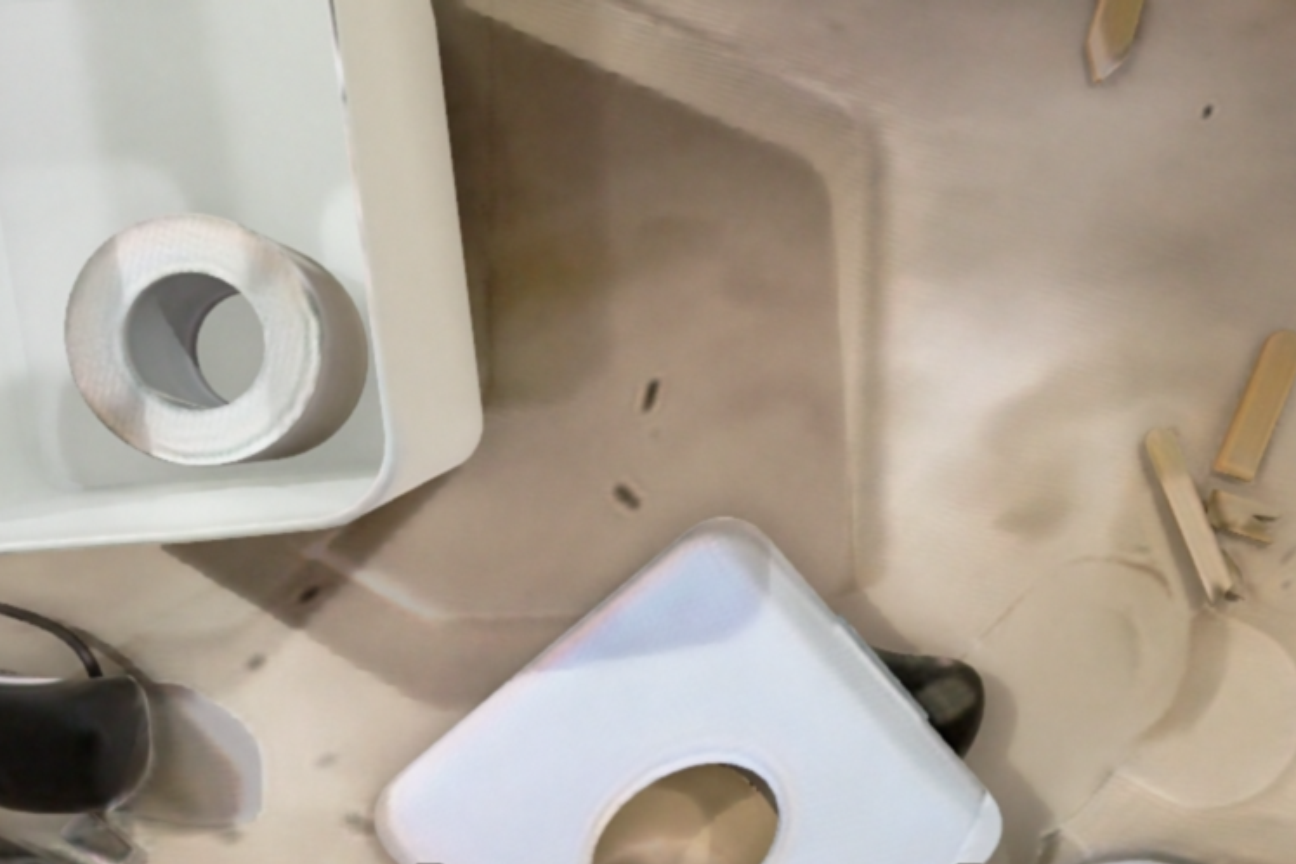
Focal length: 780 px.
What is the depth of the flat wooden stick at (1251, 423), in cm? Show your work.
True size ≈ 4.2 cm
Edge pixels: (1230, 475), (1290, 331)
Size in the image = √((1290 − 1230)² + (475 − 331)²) = 156 px
Distance from the camera = focal length × true size / size in the image = 780 × 4.2 / 156 = 21.0 cm
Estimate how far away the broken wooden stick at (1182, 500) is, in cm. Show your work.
True size ≈ 5.2 cm
Edge pixels: (1152, 426), (1223, 596)
Size in the image = √((1223 − 1152)² + (596 − 426)²) = 184 px
Distance from the camera = focal length × true size / size in the image = 780 × 5.2 / 184 = 22.0 cm
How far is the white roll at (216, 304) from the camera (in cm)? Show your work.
True size ≈ 5.4 cm
Edge pixels: (216, 217), (216, 466)
Size in the image = 466 − 217 = 249 px
Distance from the camera = focal length × true size / size in the image = 780 × 5.4 / 249 = 16.9 cm
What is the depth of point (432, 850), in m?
0.206
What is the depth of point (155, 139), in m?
0.193
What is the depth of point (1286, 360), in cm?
21.6
